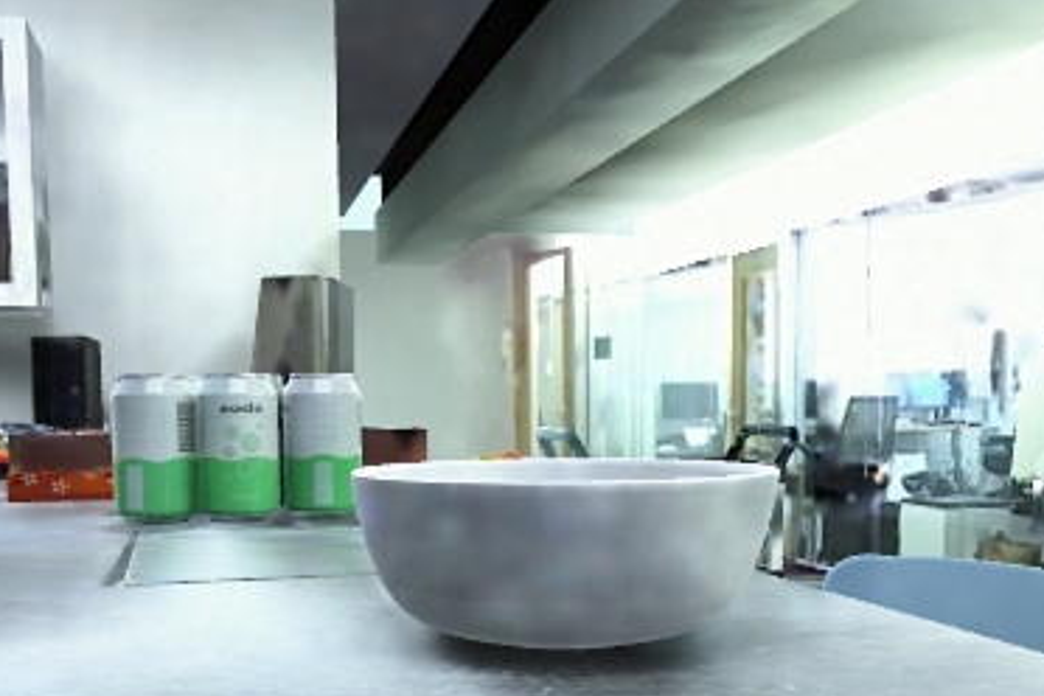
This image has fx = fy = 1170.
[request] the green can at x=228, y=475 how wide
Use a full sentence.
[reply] The real-world width of the green can at x=228, y=475 is close to 6.4 centimetres.
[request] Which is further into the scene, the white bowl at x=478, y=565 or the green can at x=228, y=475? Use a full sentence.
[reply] Between the white bowl at x=478, y=565 and the green can at x=228, y=475, the one lying at greater depth is the green can.
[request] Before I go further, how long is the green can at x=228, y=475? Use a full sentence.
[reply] The span of the green can at x=228, y=475 along its longest direction is 12.0 centimetres.
